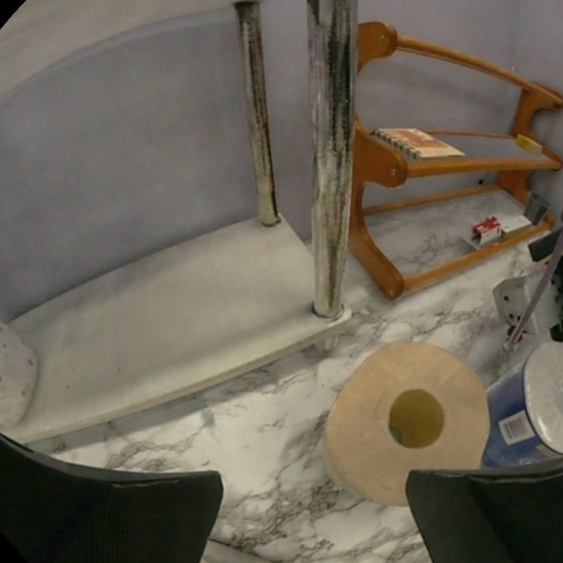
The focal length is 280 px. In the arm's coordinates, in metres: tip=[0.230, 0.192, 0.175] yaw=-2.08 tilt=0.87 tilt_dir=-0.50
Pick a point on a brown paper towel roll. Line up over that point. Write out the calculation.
Brown paper towel roll: at (451, 420)
Spot straight below the gripper: (318, 479)
Gap right in the image ≈ 0.086 m
Gap up in the image ≈ 0.028 m
Image right, in the arm's axes = (cos(yaw), sin(yaw)) = (cos(-2.08), sin(-2.08)) = (-0.487, -0.873)
Image up, in the arm's axes = (-sin(yaw), cos(yaw)) = (0.873, -0.487)
Move = gap right × image right + gap up × image up = 0.086 × (-0.487, -0.873) + 0.028 × (0.873, -0.487) = (-0.017, -0.089) m
New position = tip + move = (0.230, 0.192) + (-0.017, -0.089) = (0.213, 0.103) m
Distance to move = √((-0.017)² + (-0.089)²) = 0.091 m
Already lined up (within 0.02 m)? 0.091 ≥ 0.02, so no
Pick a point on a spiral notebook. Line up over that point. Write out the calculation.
Spiral notebook: at (436, 149)
Spot straight below the gripper: (318, 479)
Gap right in the image ≈ 0.149 m
Gap up in the image ≈ 0.309 m
Image right, in the arm's axes = (cos(yaw), sin(yaw)) = (cos(-2.08), sin(-2.08)) = (-0.487, -0.873)
Image up, in the arm's axes = (-sin(yaw), cos(yaw)) = (0.873, -0.487)
Move = gap right × image right + gap up × image up = 0.149 × (-0.487, -0.873) + 0.309 × (0.873, -0.487) = (0.197, -0.281) m
New position = tip + move = (0.230, 0.192) + (0.197, -0.281) = (0.427, -0.089) m
Distance to move = √(0.197² + (-0.281)²) = 0.343 m
Already lined up (within 0.02 m)? 0.343 ≥ 0.02, so no
